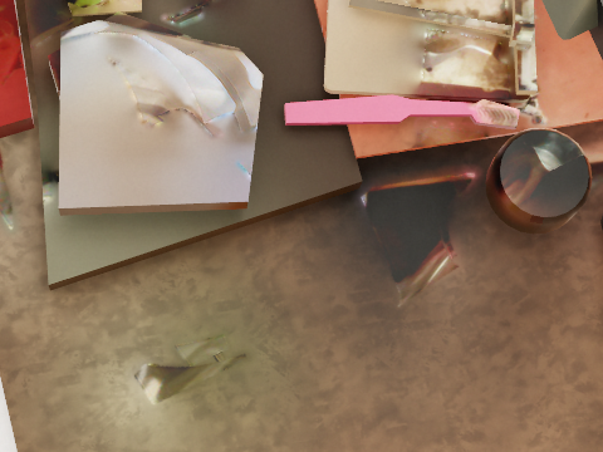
<question>What distance separates the dark jar located at (549, 178) from the camera in metres? Round it. Just the number.</question>
<answer>1.00</answer>
<question>What's the z-distance of the pink toothbrush located at (304, 114) from the camera in metres? Round it. Just the number.</question>
<answer>1.01</answer>
<question>What is the direct line distance between the dark jar located at (549, 178) and the point at (383, 43) in metres? Round it. Just the number.</question>
<answer>0.13</answer>
